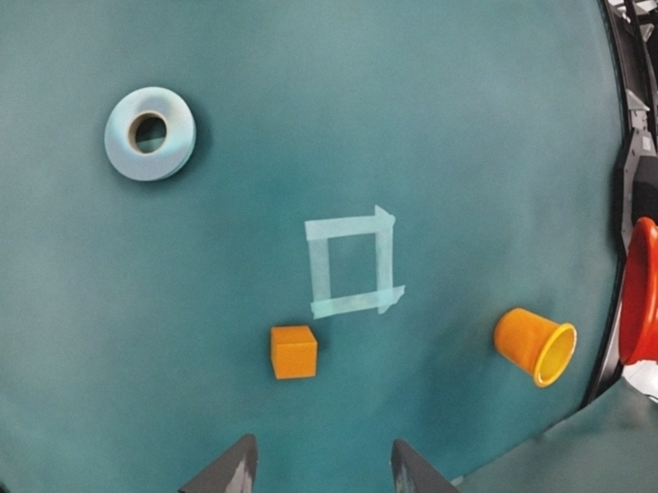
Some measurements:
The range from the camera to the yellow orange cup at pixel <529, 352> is 223 mm.
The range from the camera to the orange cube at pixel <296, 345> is 185 mm.
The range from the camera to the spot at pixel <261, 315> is 202 mm.
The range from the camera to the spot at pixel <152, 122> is 159 mm.
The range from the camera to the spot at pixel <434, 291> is 239 mm.
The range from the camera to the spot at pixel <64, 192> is 148 mm.
